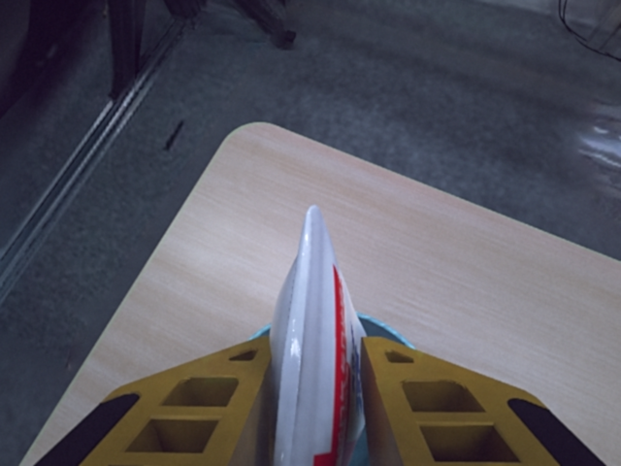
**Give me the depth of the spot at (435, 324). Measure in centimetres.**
24.7 cm

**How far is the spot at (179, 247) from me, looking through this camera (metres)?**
0.272 m

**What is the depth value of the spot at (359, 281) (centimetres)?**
25.8 cm

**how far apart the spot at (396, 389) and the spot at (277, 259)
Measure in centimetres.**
20.2 cm

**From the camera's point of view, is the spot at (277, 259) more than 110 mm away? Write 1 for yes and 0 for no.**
1

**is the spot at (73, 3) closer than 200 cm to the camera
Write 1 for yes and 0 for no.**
1

